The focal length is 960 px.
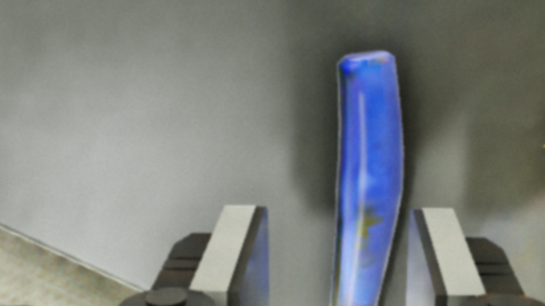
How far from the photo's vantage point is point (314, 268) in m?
0.188

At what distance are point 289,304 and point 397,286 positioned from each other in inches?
0.85

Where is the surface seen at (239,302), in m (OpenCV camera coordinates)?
(-0.004, 0.019, 0.124)

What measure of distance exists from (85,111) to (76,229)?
24mm

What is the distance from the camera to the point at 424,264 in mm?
134

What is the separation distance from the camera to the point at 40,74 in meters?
0.181

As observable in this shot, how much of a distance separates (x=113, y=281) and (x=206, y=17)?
1.063 ft

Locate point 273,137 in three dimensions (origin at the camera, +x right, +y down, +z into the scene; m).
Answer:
(0.000, -0.003, 0.181)

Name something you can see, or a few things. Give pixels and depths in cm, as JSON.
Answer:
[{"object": "blue pen cap", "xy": [366, 107], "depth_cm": 16.8}]

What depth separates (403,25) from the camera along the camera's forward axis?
0.566 feet

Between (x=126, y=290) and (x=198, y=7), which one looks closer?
(x=198, y=7)

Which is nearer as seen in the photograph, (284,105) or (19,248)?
(284,105)

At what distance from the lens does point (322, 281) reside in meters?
0.189

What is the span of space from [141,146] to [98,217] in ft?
0.057

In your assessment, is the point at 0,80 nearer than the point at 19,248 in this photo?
Yes

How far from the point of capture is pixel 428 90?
0.176 metres

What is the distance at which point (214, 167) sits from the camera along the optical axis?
0.184 metres

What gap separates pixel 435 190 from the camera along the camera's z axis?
0.181 meters
